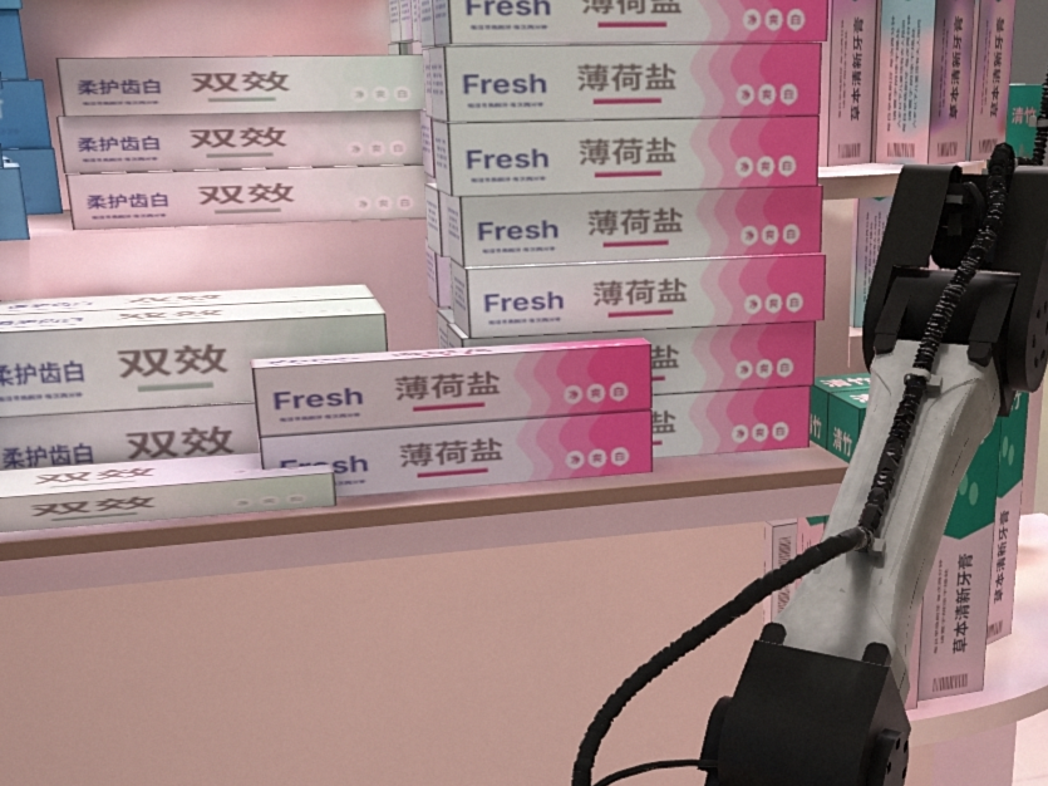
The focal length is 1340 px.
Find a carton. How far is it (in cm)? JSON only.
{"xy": [992, 106], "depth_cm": 105.2}
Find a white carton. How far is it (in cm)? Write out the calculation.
Pixel: (206, 79)
Edge pixels: (240, 56), (240, 112)
Span in the image = 112 − 56 = 56 px
Physical span ≈ 3.6 cm
Distance = focal length × physical span / span in the image = 1340 × 3.6 / 56 = 86.1 cm
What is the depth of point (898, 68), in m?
1.010
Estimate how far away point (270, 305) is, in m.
0.841
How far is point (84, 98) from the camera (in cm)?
87.4
